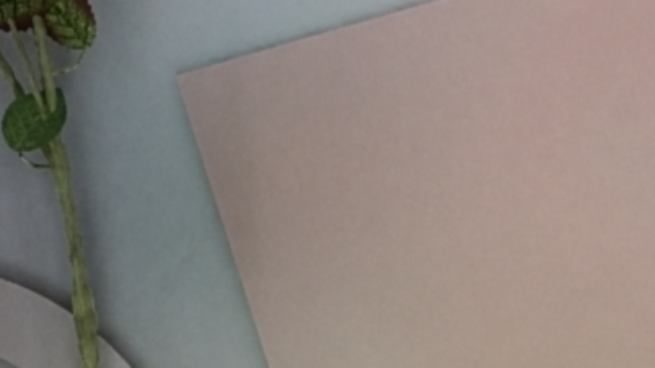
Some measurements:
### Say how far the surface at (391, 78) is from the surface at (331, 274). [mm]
85

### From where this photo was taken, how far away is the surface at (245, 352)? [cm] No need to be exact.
22

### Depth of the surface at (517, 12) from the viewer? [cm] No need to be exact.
25

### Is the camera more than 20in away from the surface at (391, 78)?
no

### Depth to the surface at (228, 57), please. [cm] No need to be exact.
22

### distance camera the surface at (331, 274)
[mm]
222

